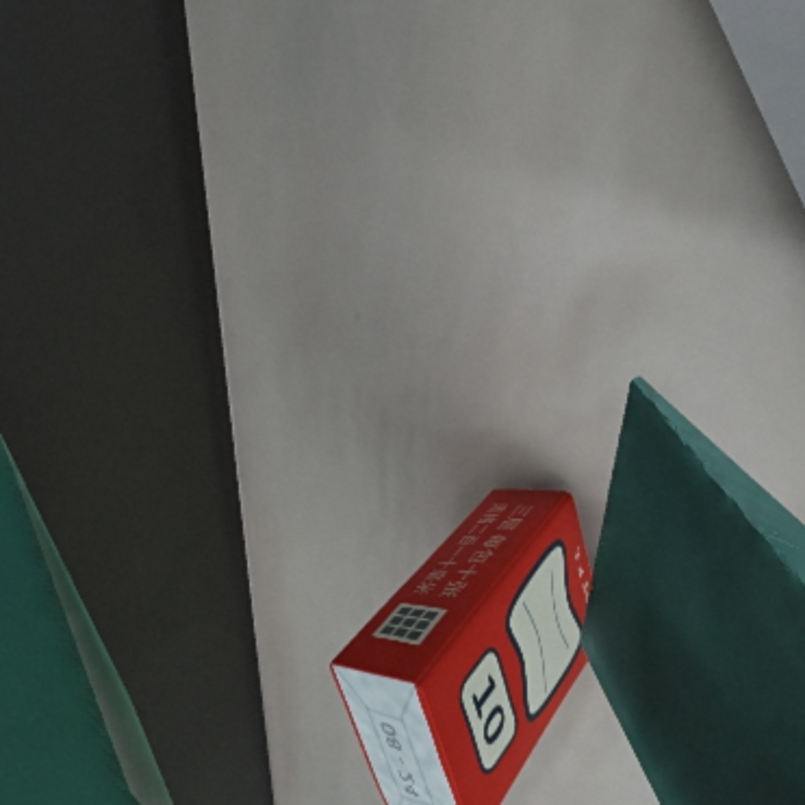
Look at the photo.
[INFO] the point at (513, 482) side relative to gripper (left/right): right
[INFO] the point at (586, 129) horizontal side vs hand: right
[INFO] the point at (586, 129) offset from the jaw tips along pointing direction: 102 millimetres
